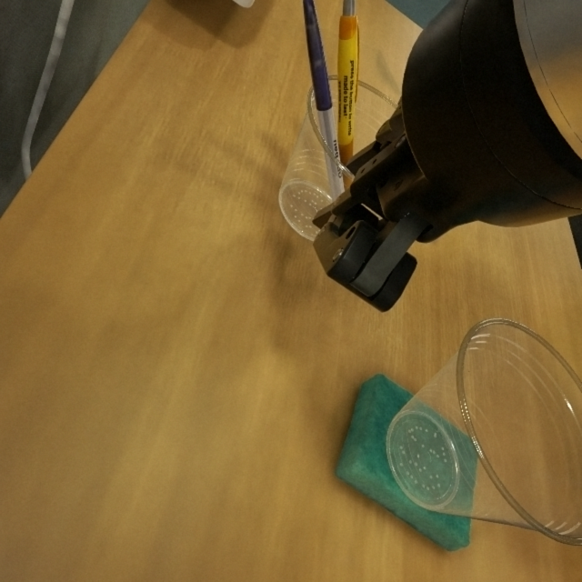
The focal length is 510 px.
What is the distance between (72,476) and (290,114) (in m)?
0.295

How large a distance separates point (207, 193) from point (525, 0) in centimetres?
23.0

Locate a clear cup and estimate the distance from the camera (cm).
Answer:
(451, 427), 20.6 cm

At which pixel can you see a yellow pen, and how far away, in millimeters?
(346, 45), 283 millimeters

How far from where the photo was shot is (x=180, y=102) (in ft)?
1.084

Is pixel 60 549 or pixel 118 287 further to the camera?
pixel 118 287

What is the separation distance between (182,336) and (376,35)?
43.7 centimetres

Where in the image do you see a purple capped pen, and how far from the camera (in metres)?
(325,99), 0.276 metres

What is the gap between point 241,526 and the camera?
0.221 metres

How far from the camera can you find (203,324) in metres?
0.260

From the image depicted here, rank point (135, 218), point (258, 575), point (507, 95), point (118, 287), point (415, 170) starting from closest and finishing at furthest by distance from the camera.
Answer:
1. point (507, 95)
2. point (415, 170)
3. point (258, 575)
4. point (118, 287)
5. point (135, 218)

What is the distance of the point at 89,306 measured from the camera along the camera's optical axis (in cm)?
23.3

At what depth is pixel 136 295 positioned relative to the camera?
0.814 feet

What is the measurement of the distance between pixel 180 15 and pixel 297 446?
1.045 ft

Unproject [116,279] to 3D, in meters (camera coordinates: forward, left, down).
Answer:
(0.247, 0.085, -0.006)

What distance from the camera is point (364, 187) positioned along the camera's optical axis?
208 mm

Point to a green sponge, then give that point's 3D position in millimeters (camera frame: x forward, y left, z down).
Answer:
(373,403), at (271, -44, 60)

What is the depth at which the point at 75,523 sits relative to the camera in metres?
0.190

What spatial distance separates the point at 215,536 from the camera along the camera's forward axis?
0.214 metres

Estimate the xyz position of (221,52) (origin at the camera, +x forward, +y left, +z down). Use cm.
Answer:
(38.0, 5.2, -17.9)

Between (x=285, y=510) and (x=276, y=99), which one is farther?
(x=276, y=99)
